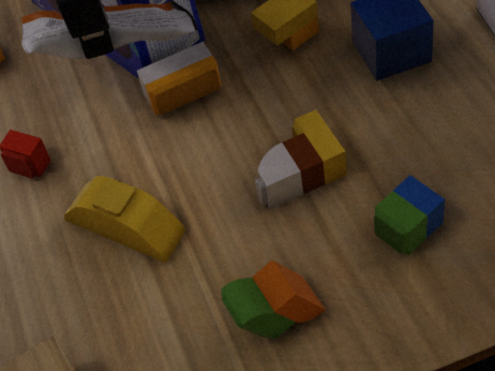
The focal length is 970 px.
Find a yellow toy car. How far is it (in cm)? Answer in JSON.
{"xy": [102, 208], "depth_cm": 74.2}
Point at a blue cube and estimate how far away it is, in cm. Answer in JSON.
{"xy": [392, 35], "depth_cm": 79.0}
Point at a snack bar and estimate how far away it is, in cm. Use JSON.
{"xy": [161, 17], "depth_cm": 73.3}
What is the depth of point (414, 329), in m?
0.676
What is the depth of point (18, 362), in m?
0.661
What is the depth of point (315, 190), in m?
0.767
